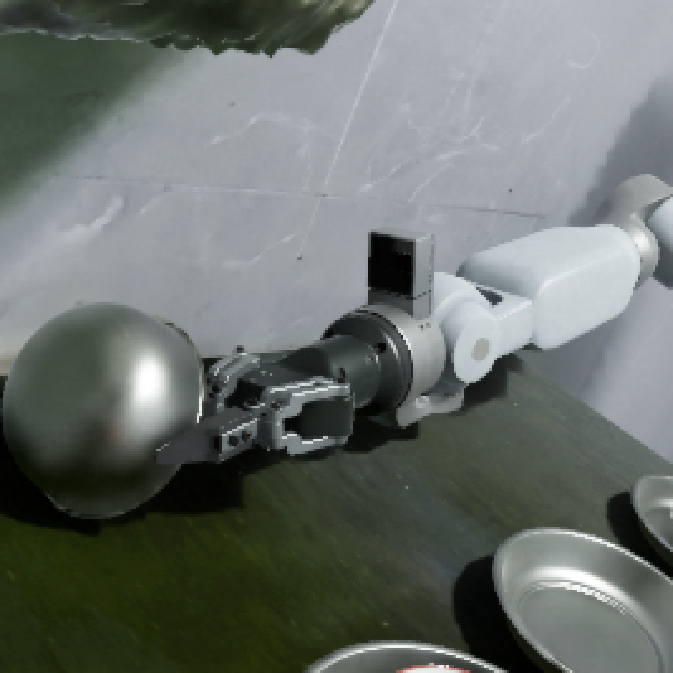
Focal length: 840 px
pixel (x=523, y=565) range from camera (inches)	21.2
which farther the steel bowl at (x=147, y=374) vs the large steel plate at (x=618, y=644)	large steel plate
pixel (x=391, y=243) z-depth (inches)	22.0
closer: pixel (x=195, y=364) or pixel (x=167, y=26)	pixel (x=167, y=26)
